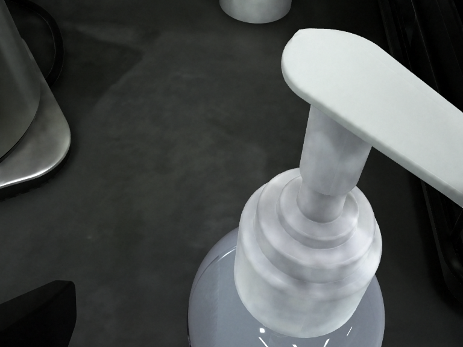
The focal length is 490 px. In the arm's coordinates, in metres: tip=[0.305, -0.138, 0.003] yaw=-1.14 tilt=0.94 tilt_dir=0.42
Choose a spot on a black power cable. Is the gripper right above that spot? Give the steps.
Black power cable: pixel (58, 34)
Where the gripper would land: (264, 337)
Gap right in the picture ~ -0.150 m
Gap up in the picture ~ 0.284 m
Picture right, in the arm's axes = (cos(yaw), sin(yaw)) = (cos(-1.14), sin(-1.14)) = (0.418, -0.909)
Picture up, in the arm's axes = (-sin(yaw), cos(yaw)) = (0.909, 0.418)
Move = gap right * picture right + gap up * picture up = -0.150 * (0.418, -0.909) + 0.284 * (0.909, 0.418) = (0.195, 0.255) m
New position = tip + move = (0.305, -0.138) + (0.195, 0.255) = (0.500, 0.117) m
Distance to move = sqrt(0.195**2 + 0.255**2) = 0.321 m
Lined up (within 0.02 m)? 0.321 >= 0.02, so no
